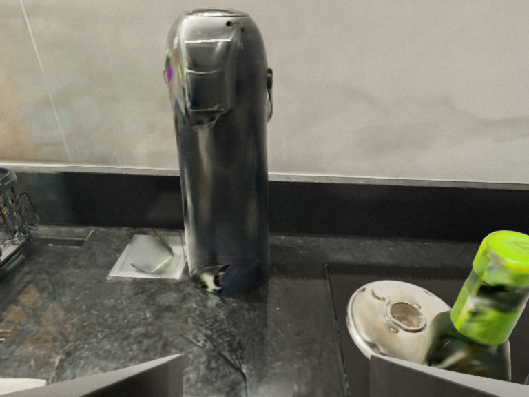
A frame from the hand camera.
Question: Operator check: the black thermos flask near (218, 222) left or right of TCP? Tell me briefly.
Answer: Should be left.

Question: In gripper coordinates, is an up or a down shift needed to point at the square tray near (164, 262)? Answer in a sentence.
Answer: It's down in the gripper's frame.

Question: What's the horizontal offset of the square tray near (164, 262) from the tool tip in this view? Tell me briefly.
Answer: Something like 5.7 inches left.

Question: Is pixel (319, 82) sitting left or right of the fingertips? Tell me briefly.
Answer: Looks like right.

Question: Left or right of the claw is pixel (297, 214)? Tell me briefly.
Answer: From what I can see, right.

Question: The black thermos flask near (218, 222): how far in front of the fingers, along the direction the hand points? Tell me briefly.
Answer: Roughly 10.7 inches.

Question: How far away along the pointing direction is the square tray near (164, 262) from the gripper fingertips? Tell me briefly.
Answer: About 14.4 inches, forward only.

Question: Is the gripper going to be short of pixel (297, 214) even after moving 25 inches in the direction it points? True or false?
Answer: False.

